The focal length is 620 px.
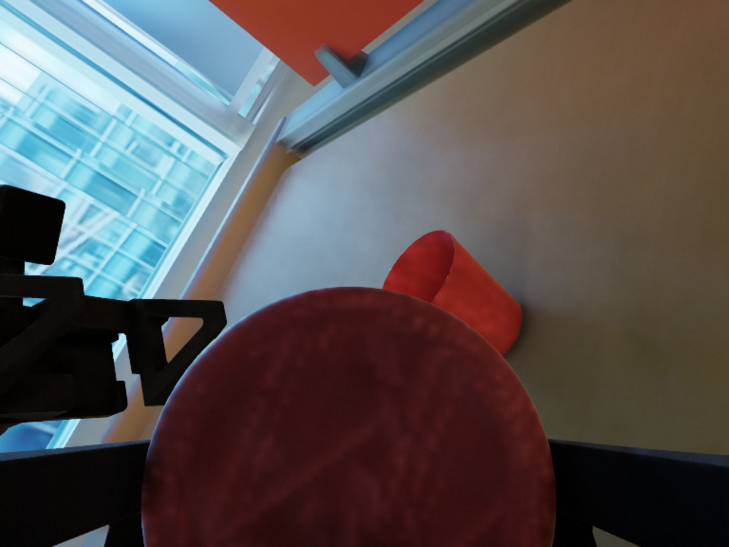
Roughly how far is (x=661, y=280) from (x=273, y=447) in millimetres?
337

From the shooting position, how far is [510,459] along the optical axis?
0.081 metres

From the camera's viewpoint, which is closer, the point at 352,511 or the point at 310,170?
the point at 352,511

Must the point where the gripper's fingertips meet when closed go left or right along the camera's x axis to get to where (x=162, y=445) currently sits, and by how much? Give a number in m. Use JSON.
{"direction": "left", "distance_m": 0.024}

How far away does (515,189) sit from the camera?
0.535 metres

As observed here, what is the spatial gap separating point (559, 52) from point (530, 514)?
0.602 meters

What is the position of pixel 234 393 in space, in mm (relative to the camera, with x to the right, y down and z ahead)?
(-18, 16, 84)

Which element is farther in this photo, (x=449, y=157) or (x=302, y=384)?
(x=449, y=157)

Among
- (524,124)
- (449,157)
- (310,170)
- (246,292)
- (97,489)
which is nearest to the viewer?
(97,489)

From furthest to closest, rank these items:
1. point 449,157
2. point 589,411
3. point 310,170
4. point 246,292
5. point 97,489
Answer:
1. point 310,170
2. point 246,292
3. point 449,157
4. point 589,411
5. point 97,489

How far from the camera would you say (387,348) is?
87 millimetres

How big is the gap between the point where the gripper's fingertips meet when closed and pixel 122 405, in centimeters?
30.8

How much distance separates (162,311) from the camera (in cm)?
37.2

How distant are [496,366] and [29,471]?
5.8 cm

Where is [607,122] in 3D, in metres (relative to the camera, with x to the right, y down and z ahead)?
(0.190, -0.118, 0.483)

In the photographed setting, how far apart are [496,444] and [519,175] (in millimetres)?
488

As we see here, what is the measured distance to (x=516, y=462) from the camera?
8.0cm

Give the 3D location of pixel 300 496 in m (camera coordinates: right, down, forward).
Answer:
(-0.008, 0.028, 0.079)

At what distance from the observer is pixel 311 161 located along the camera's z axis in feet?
3.627

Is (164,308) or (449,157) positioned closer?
(164,308)

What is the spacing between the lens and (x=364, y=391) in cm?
8.5

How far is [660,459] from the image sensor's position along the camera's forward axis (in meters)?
0.063

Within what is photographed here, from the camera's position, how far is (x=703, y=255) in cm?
34.8

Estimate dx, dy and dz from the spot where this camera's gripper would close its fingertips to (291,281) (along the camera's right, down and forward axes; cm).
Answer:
(-9.9, -2.4, 75.3)

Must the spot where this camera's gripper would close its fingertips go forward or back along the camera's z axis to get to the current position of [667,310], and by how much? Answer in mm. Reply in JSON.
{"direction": "forward", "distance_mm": 240}
